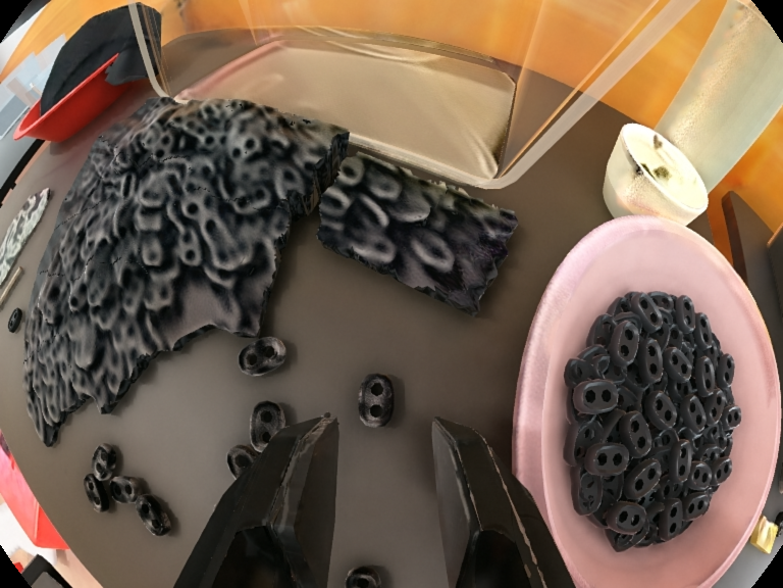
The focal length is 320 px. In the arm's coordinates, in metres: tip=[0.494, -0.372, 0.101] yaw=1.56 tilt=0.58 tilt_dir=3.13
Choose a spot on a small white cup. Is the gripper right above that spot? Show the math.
Small white cup: at (632, 173)
Where the gripper would land: (384, 423)
Error right in the image: about 0.132 m
Error up in the image: about 0.110 m
Image right, in the arm's axes = (cos(yaw), sin(yaw)) = (cos(1.56), sin(1.56)) = (0.011, 1.000)
Image up, in the arm's axes = (-sin(yaw), cos(yaw)) = (-1.000, 0.011)
Move = error right * image right + error up * image up = 0.132 * (0.011, 1.000) + 0.110 * (-1.000, 0.011) = (-0.109, 0.133) m
Goal = tip + move = (0.494, -0.372) + (-0.109, 0.133) = (0.385, -0.239) m
Length of the move = sqrt((-0.109)^2 + 0.133^2) = 0.172 m
Lined up (within 0.02 m)? 0.172 >= 0.02, so no
